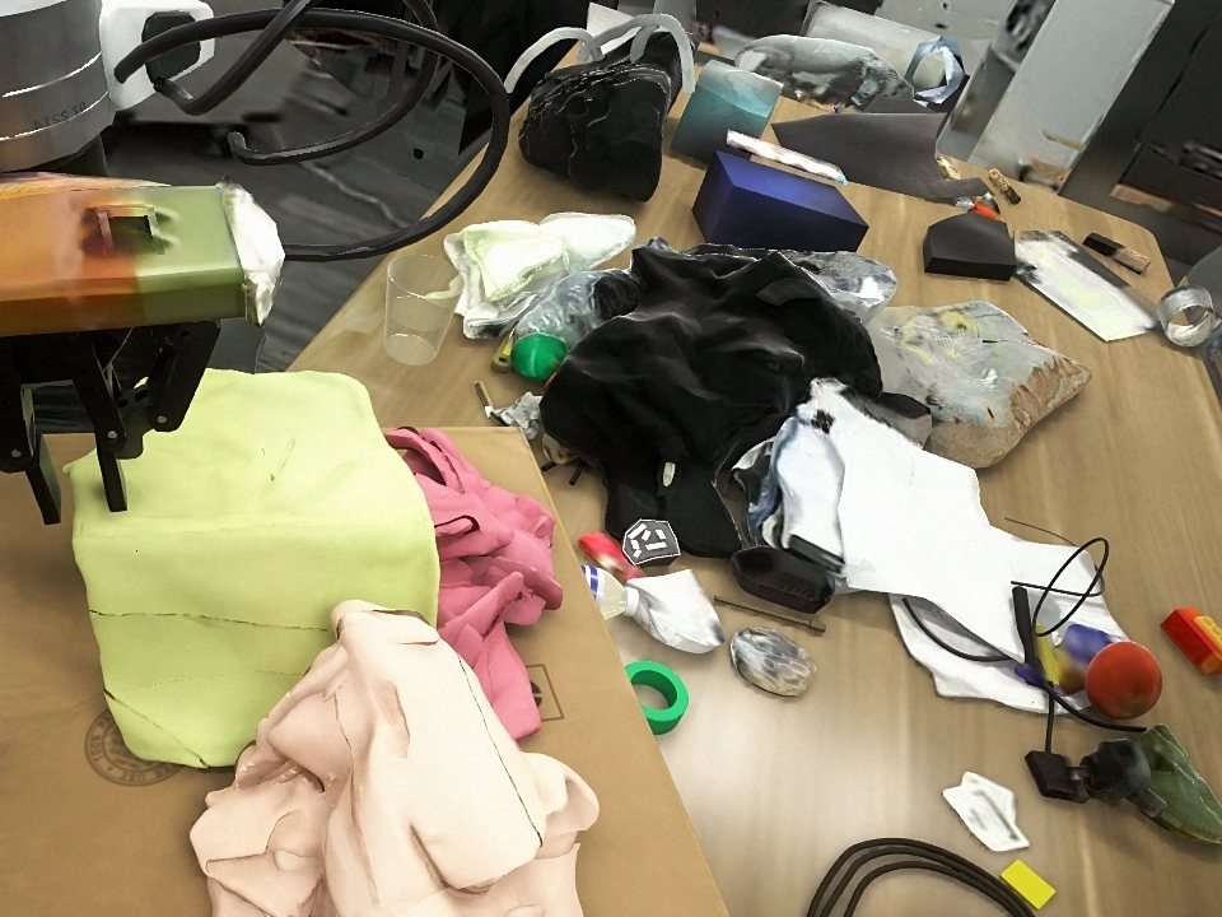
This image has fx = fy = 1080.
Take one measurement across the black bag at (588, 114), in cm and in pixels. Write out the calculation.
True span ≈ 27.5 cm
Endpoints: (564, 177), (624, 23)
Span in pixels = √((624 − 564)² + (177 − 23)²) = 165 px
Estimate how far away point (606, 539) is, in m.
1.11
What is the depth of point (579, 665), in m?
0.65
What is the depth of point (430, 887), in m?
0.44
